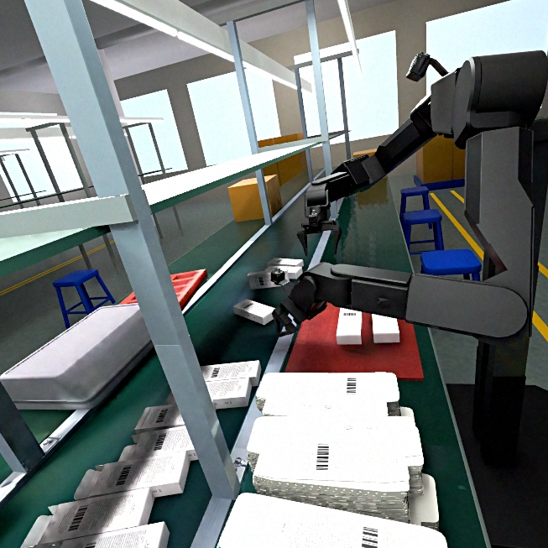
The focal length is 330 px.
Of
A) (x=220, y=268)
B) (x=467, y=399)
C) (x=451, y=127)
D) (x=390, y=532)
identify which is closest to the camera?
(x=390, y=532)

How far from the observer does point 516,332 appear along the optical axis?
1.560 feet

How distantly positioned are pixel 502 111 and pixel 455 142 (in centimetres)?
8.4

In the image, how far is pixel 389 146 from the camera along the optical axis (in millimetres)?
1058

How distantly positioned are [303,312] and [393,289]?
8.60 inches

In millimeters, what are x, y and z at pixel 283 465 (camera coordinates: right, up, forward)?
(12, -244, 424)

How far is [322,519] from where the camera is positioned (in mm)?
359

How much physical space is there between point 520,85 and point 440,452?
59.7 cm

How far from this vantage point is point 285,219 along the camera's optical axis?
239.1 centimetres

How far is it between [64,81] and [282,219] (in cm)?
210.9

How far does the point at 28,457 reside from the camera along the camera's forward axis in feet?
2.192

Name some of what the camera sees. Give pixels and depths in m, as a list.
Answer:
- bin [50, 372]: 0.795 m
- white box [79, 526]: 0.527 m
- flat carton [310, 456]: 0.429 m

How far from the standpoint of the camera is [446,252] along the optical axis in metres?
2.082

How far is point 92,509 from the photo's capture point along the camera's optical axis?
0.549 m

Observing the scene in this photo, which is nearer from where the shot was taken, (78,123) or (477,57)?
(78,123)

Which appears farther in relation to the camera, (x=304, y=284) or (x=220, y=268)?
(x=220, y=268)

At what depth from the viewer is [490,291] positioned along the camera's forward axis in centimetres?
49.4

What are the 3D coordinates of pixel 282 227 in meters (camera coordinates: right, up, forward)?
(0.056, 0.300, 2.182)
